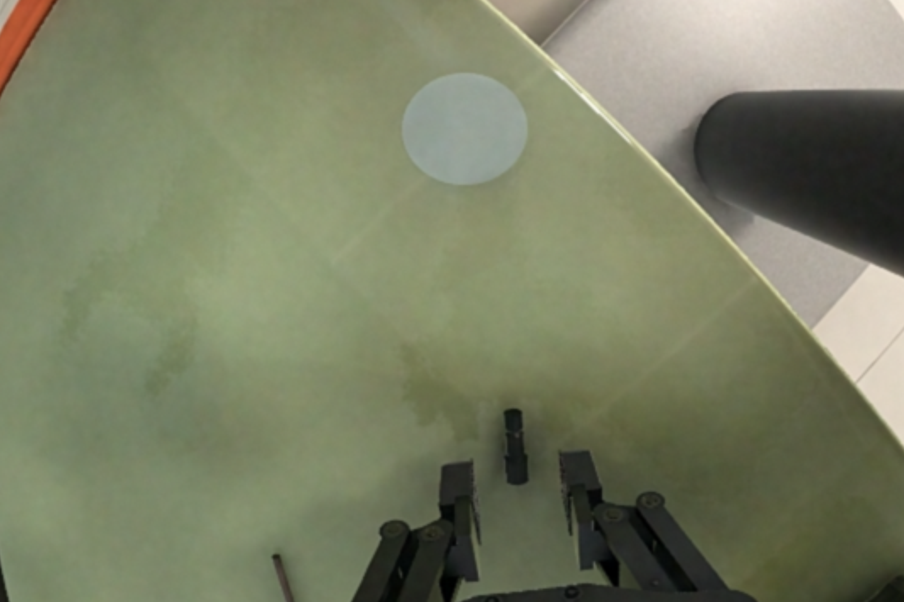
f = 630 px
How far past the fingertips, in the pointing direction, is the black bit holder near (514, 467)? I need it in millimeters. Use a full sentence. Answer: For the fingertips to be even with the black bit holder near (514, 467), the arm must advance 8 millimeters.
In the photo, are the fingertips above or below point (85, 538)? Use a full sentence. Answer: The fingertips appear above point (85, 538) in the photo.
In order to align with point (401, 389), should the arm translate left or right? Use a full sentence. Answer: For alignment with point (401, 389), the direction of travel is left.
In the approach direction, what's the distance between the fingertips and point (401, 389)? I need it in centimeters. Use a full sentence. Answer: In the gripper's forward direction, the gap from the tips to point (401, 389) measures 1.9 centimeters.
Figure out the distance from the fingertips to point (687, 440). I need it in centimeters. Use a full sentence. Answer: Point (687, 440) lies roughly 5.9 centimeters from the fingertips.
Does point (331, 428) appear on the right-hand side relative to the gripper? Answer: no
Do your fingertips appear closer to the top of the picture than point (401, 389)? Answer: No.
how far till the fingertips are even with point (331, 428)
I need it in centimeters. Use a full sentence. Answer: Looking down the gripper's axis, the fingertips are behind point (331, 428) by 1.8 centimeters.
